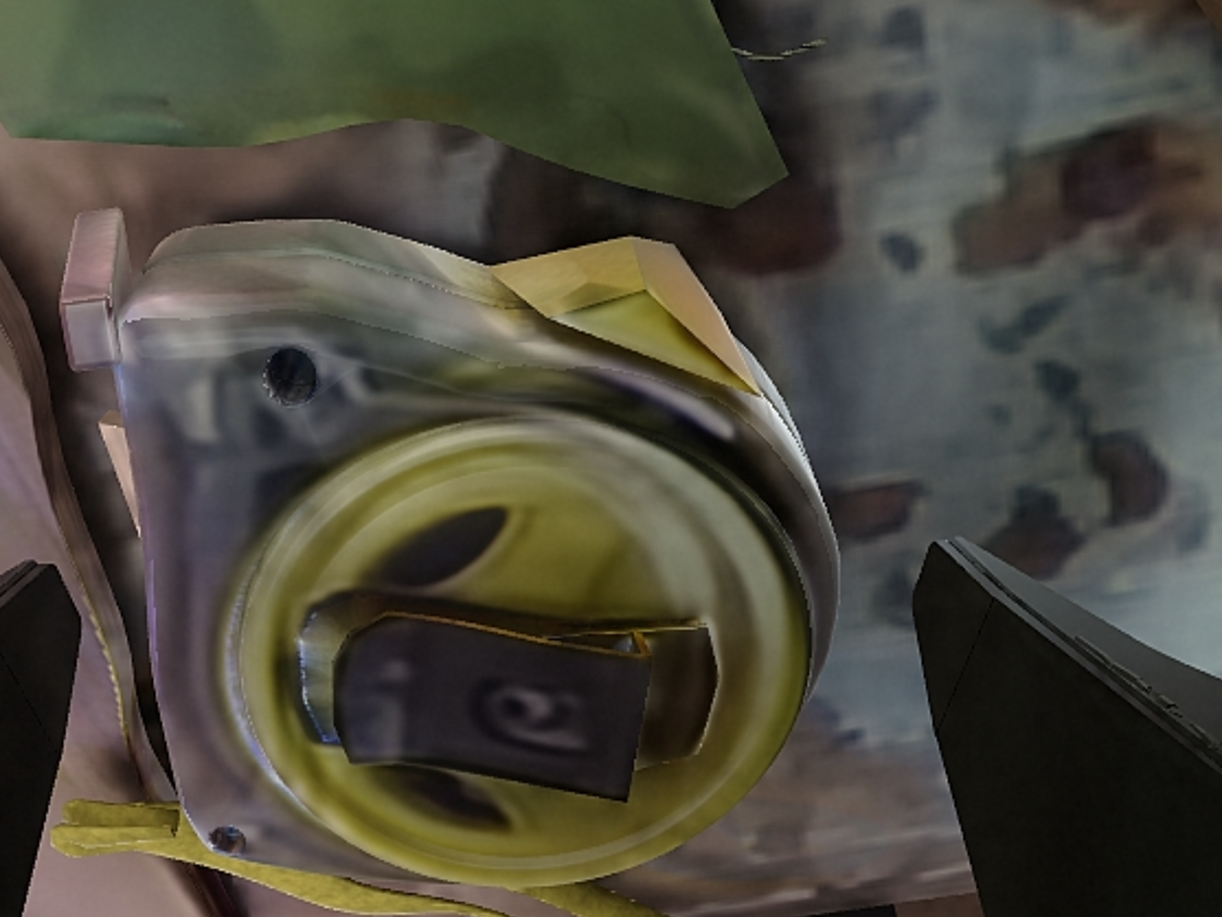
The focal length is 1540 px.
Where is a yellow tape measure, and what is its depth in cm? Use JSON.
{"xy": [606, 650], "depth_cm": 13.8}
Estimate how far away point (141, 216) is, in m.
0.155
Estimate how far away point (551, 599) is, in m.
0.142
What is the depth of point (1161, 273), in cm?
15.7
